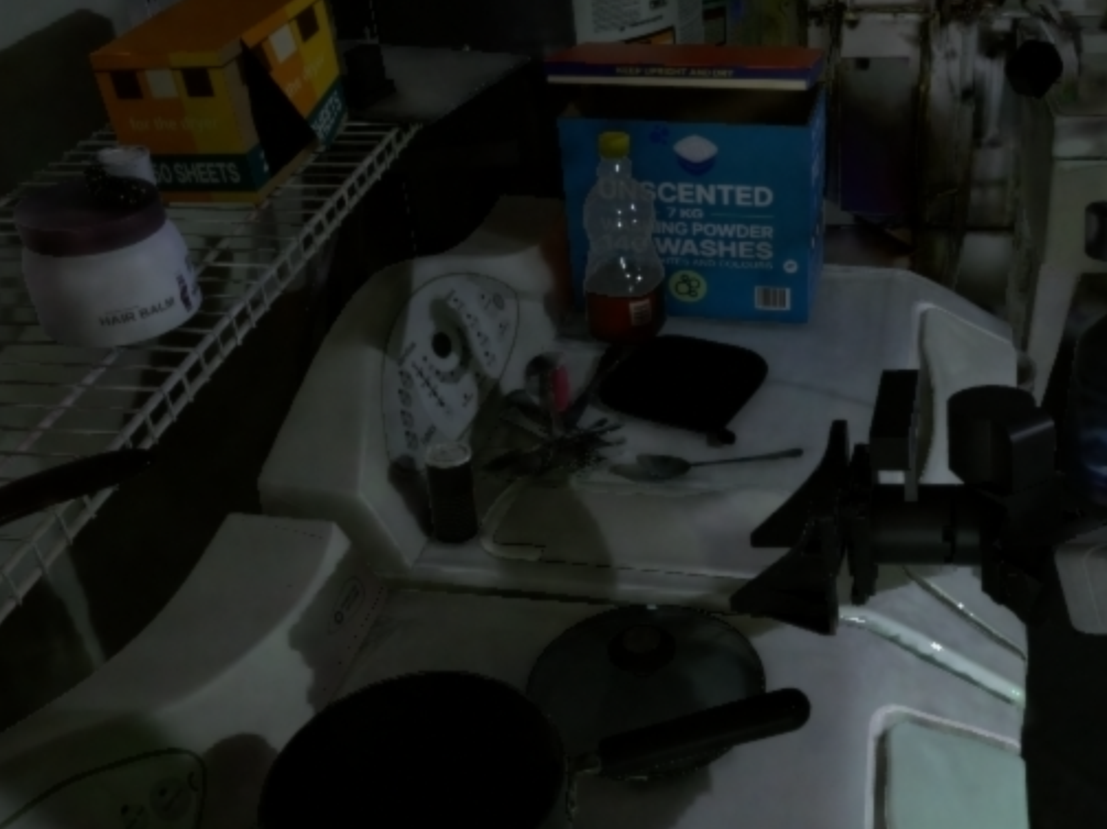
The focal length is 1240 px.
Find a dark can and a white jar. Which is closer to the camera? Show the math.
Dark can: pixel (441, 467), depth ≈ 110.0 cm
White jar: pixel (80, 286), depth ≈ 81.1 cm
Depths: 81.1 < 110.0
Closer to the camera: white jar
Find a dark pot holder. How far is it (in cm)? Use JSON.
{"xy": [652, 377], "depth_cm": 137.2}
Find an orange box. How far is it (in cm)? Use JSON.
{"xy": [265, 106], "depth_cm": 103.9}
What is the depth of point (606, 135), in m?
1.36
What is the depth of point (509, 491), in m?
1.21
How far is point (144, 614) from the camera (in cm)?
136.9
